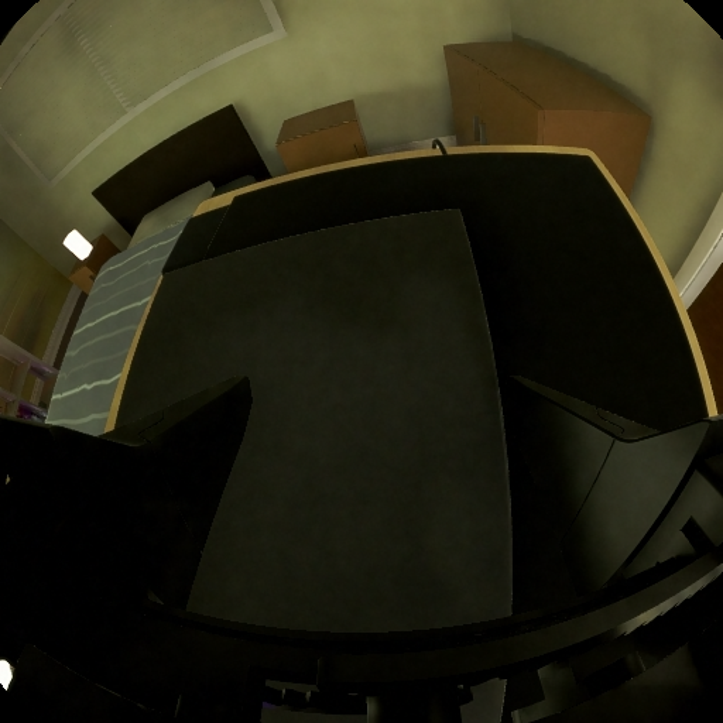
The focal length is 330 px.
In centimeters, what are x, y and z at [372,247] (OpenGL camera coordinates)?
(0.6, 6.4, -18.1)

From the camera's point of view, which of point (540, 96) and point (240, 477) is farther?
point (540, 96)

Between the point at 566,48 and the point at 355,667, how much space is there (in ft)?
6.013

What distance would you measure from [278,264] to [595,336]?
187 millimetres

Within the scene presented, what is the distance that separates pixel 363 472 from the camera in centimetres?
12.7

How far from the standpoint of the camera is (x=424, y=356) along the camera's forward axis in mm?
143

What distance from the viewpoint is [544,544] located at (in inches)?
4.46

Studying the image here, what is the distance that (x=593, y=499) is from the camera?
61 millimetres

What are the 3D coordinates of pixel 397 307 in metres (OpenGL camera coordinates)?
(0.017, 0.026, -0.158)

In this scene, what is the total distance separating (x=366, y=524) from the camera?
0.386 ft

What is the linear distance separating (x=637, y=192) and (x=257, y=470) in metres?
1.463

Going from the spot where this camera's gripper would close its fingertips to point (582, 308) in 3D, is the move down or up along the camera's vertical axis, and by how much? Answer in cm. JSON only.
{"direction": "up", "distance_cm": 3.9}

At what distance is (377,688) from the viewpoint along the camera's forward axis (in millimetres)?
21

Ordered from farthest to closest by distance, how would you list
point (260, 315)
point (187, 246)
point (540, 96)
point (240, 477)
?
point (540, 96)
point (187, 246)
point (260, 315)
point (240, 477)

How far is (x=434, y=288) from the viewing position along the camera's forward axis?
15.8 cm

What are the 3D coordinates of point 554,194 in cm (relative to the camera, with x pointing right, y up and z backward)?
(14.3, 12.4, -19.7)

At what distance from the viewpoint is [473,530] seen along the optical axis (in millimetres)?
107

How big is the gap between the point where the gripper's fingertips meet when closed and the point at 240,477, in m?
0.081

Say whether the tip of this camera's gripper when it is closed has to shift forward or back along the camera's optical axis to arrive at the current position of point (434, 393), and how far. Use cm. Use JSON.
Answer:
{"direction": "forward", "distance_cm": 2.7}

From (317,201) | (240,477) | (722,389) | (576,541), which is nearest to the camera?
(576,541)

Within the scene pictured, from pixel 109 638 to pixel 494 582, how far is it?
0.382ft

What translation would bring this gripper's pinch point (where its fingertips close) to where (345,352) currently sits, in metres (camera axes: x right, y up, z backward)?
(-0.014, 0.014, -0.046)

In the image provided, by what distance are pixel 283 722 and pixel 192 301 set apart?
246 millimetres

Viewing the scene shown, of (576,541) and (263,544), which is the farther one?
(263,544)

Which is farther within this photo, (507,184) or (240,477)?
(507,184)

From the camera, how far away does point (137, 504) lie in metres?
0.050

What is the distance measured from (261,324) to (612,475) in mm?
169
